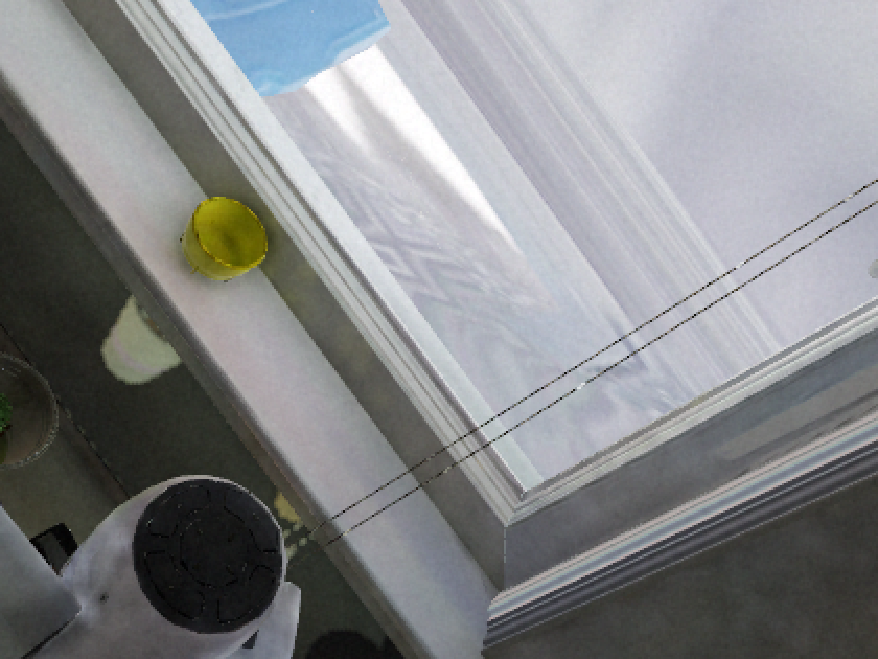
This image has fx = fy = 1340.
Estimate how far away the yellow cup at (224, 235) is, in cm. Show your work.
Real span ≈ 6.1 cm
Opposite edges: (184, 256), (258, 219)
Span in the image = √((258 − 184)² + (256 − 219)²) = 83 px
Distance = focal length × real span / span in the image = 1340 × 6.1 / 83 = 98.5 cm
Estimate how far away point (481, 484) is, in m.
0.983
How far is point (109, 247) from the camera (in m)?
1.011
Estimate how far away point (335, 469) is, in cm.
96.8
